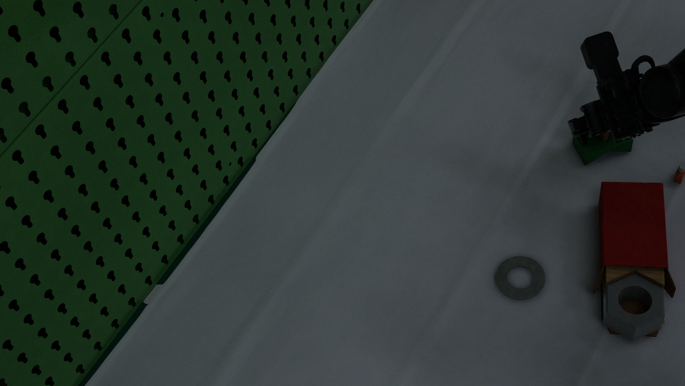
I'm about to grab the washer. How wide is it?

8 cm

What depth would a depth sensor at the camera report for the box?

144 cm

